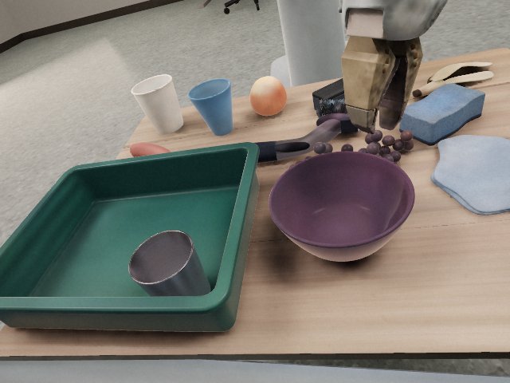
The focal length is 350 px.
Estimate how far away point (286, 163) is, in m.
0.575
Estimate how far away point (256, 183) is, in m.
0.518
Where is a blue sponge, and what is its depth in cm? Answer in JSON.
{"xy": [422, 116], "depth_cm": 51.1}
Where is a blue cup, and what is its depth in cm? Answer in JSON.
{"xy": [217, 104], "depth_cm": 63.5}
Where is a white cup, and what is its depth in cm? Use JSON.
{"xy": [153, 100], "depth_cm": 69.7}
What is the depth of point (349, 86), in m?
0.360
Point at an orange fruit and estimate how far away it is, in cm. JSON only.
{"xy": [268, 91], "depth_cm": 67.0}
